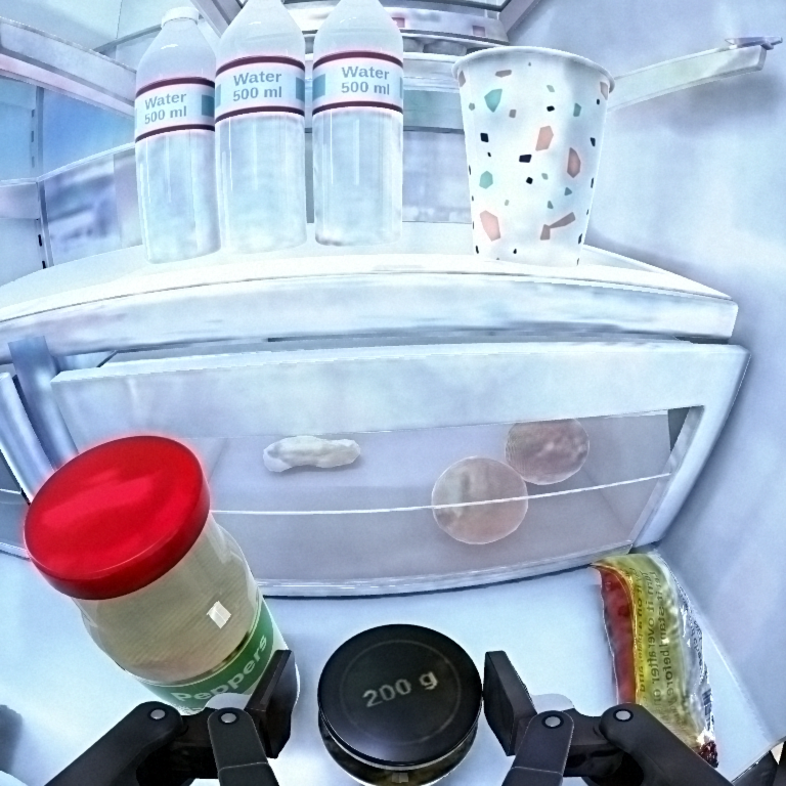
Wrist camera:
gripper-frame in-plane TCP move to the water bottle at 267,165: Left 3.0 inches / up 9.6 inches.
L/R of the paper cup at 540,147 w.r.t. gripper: Right.
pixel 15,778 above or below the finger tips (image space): Below.
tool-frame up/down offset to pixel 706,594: Down 1.5 inches.
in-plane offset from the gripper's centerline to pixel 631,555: Right 6.0 inches / up 0.0 inches.
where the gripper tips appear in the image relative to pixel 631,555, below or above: Below.
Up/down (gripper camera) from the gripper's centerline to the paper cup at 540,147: Up.
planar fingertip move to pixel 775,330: Right 8.6 inches / up 5.4 inches.
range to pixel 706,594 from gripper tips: 9.3 inches.
